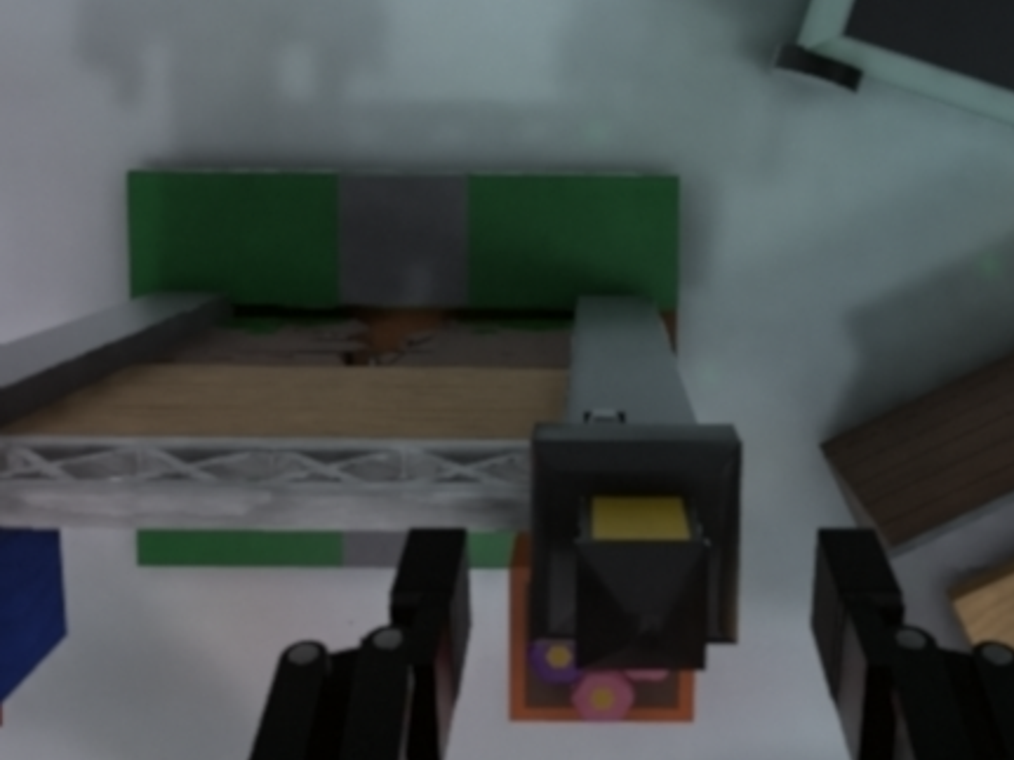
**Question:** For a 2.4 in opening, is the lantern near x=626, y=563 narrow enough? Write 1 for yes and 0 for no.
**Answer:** 1

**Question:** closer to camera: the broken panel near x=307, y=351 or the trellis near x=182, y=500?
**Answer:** trellis

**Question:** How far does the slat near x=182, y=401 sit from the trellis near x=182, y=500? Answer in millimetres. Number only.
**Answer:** 71

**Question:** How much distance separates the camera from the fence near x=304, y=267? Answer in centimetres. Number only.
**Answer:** 37.3

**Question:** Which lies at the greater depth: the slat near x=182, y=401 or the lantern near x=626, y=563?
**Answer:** slat

